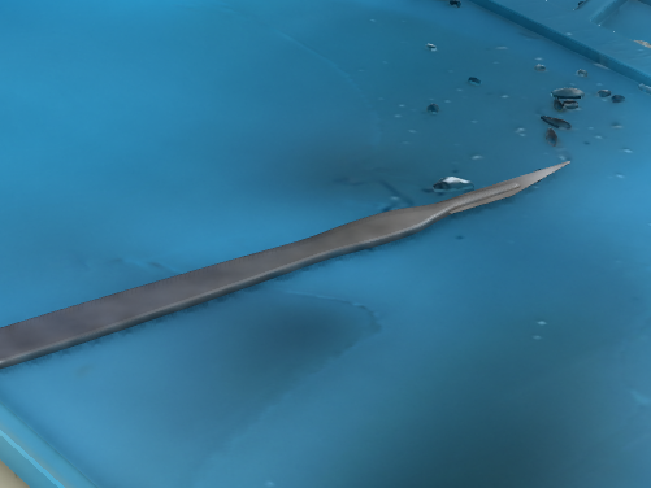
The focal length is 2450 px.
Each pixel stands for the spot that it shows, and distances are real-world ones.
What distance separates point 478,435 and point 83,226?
0.104 m

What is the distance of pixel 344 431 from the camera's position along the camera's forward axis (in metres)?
0.400

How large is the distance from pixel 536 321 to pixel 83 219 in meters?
0.092

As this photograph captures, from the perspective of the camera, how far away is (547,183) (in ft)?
1.629

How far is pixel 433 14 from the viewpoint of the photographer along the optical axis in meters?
0.585

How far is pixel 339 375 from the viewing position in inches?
16.45

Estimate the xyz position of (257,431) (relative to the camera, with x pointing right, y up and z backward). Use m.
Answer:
(-0.011, -0.031, -0.399)

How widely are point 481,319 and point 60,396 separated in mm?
80

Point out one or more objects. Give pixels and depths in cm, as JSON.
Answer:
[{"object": "silver metal scalpel", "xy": [286, 261], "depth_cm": 45.3}]

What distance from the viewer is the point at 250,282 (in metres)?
0.446

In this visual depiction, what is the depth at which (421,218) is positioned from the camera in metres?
0.473

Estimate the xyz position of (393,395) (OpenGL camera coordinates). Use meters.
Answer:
(0.011, -0.026, -0.412)

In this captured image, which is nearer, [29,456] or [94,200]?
[29,456]

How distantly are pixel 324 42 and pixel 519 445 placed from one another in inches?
7.37

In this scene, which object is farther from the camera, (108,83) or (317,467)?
(108,83)

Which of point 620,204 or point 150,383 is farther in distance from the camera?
point 620,204

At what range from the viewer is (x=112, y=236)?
464 millimetres

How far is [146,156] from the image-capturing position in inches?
19.69
